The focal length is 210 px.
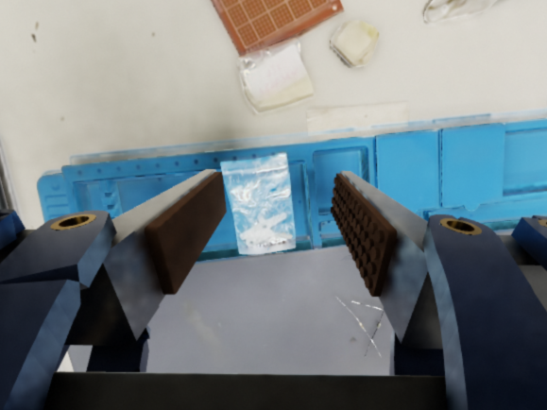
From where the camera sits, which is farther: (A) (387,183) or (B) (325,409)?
(A) (387,183)

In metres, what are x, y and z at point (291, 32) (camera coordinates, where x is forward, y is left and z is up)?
(0.136, -0.012, 0.108)

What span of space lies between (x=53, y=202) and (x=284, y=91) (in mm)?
169

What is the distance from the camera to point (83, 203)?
144 mm

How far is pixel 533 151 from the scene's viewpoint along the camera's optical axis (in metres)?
0.136

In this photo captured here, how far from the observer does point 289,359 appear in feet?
0.484

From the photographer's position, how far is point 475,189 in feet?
0.421

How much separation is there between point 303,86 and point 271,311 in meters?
0.151

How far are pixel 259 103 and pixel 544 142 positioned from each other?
19.6 centimetres

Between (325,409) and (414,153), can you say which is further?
(414,153)

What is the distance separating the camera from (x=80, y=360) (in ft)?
0.492

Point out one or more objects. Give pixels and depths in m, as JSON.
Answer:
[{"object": "small white packet", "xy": [260, 79], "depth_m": 0.135}, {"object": "small clear bag", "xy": [262, 193], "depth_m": 0.134}]

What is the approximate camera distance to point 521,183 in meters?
0.137

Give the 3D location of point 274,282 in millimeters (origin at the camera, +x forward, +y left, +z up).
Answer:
(139, -1, -52)

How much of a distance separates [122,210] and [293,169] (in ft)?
0.392

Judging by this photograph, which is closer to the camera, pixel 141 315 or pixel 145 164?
pixel 141 315

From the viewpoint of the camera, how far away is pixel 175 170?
136 millimetres

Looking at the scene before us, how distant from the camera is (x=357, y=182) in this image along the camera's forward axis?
3.01 inches
